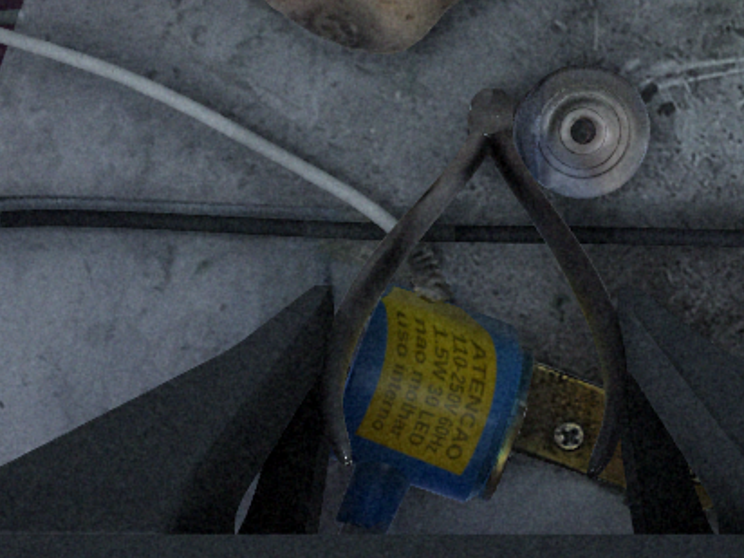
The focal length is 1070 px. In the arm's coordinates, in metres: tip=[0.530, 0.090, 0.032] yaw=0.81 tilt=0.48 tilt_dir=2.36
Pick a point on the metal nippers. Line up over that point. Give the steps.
Metal nippers: pixel (481, 116)
Going straight down, the gripper lands at: (472, 256)
Error right in the picture: about 0.002 m
Error up in the picture: about 0.033 m
Picture right, in the arm's axes = (cos(yaw), sin(yaw)) = (cos(0.81), sin(0.81)) = (0.689, 0.724)
Picture up, in the arm's axes = (-sin(yaw), cos(yaw)) = (-0.724, 0.689)
Move = error right * picture right + error up * picture up = 0.002 * (0.689, 0.724) + 0.033 * (-0.724, 0.689) = (-0.023, 0.024) m
Goal = tip + move = (0.530, 0.090) + (-0.023, 0.024) = (0.507, 0.114) m
Distance to move = sqrt((-0.023)^2 + 0.024^2) = 0.033 m
Lined up before the move (within 0.02 m)? 0.033 >= 0.02, so no
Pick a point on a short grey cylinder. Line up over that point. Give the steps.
Short grey cylinder: pixel (569, 172)
Going straight down, the gripper lands at: (472, 256)
Error right in the picture: about 0.022 m
Error up in the picture: about 0.021 m
Picture right, in the arm's axes = (cos(yaw), sin(yaw)) = (cos(0.81), sin(0.81)) = (0.689, 0.724)
Picture up, in the arm's axes = (-sin(yaw), cos(yaw)) = (-0.724, 0.689)
Move = error right * picture right + error up * picture up = 0.022 * (0.689, 0.724) + 0.021 * (-0.724, 0.689) = (0.000, 0.030) m
Goal = tip + move = (0.530, 0.090) + (0.000, 0.030) = (0.530, 0.120) m
Distance to move = sqrt(0.000^2 + 0.030^2) = 0.030 m
Lined up before the move (within 0.02 m)? 0.030 >= 0.02, so no
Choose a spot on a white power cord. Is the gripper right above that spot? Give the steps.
White power cord: pixel (380, 215)
Going straight down, the gripper lands at: (472, 256)
Error right in the picture: about -0.021 m
Error up in the picture: about 0.012 m
Picture right, in the arm's axes = (cos(yaw), sin(yaw)) = (cos(0.81), sin(0.81)) = (0.689, 0.724)
Picture up, in the arm's axes = (-sin(yaw), cos(yaw)) = (-0.724, 0.689)
Move = error right * picture right + error up * picture up = -0.021 * (0.689, 0.724) + 0.012 * (-0.724, 0.689) = (-0.023, -0.007) m
Goal = tip + move = (0.530, 0.090) + (-0.023, -0.007) = (0.507, 0.083) m
Distance to move = sqrt((-0.023)^2 + (-0.007)^2) = 0.024 m
Lined up (within 0.02 m)? 0.024 >= 0.02, so no
